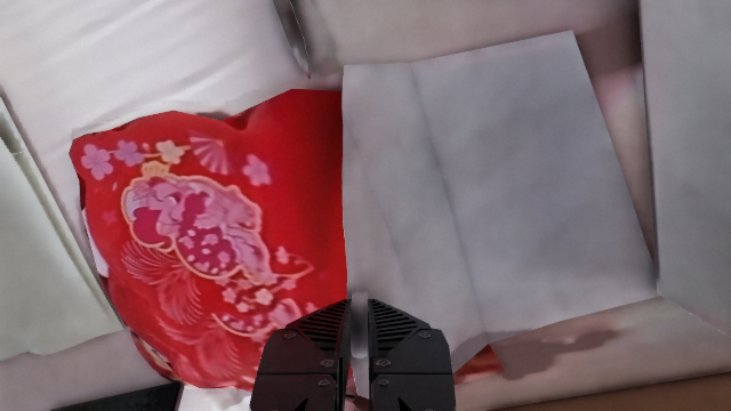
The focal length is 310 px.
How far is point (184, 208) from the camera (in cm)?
23.6
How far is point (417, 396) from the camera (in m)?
0.080
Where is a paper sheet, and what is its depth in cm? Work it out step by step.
Pixel: (435, 163)
Edge pixels: (429, 59), (508, 337)
Size in pixels = √((508 - 429)² + (337 - 59)²) = 289 px
Actual size ≈ 20.7 cm
Depth = focal length · actual size / size in pixels = 310 · 20.7 / 289 = 22.2 cm
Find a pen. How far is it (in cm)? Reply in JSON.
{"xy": [292, 31], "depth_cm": 19.5}
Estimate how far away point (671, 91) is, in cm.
16.8
